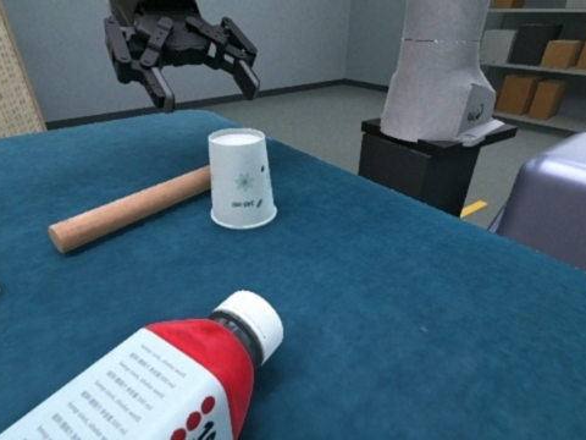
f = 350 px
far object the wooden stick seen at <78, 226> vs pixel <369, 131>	pixel <369, 131>
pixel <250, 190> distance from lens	33.6 centimeters
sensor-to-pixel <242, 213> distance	34.3 centimeters
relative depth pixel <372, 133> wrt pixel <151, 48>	30.4 centimeters
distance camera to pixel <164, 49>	34.0 centimeters
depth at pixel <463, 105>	52.7 centimeters
